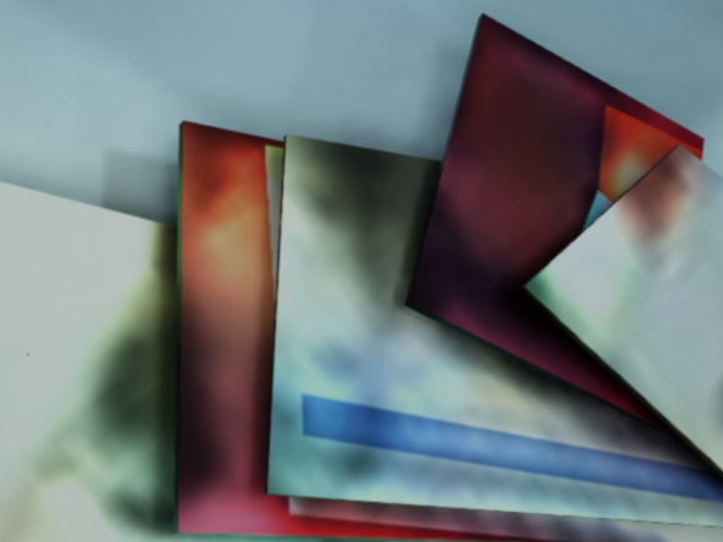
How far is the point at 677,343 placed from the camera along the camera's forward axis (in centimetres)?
20.1

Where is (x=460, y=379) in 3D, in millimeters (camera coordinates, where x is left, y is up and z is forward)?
(-12, -13, 190)

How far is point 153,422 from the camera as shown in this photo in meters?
0.176

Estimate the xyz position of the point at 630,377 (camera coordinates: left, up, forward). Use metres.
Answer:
(-0.032, -0.013, 0.194)

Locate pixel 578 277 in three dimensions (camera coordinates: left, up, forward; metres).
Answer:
(-0.026, -0.001, 0.194)

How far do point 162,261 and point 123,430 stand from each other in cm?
2.1

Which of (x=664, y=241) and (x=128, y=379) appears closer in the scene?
(x=128, y=379)

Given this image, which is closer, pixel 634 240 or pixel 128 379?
pixel 128 379

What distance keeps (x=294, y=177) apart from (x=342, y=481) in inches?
1.44

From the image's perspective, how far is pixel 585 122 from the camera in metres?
0.212

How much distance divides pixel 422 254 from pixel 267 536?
39 millimetres

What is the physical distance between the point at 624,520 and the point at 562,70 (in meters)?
0.059

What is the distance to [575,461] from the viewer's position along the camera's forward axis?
7.62 inches

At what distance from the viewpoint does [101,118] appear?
0.200 metres

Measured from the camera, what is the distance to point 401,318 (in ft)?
0.621

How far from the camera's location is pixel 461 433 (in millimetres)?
187

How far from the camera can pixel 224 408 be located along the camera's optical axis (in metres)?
0.177

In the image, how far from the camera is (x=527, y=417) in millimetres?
193
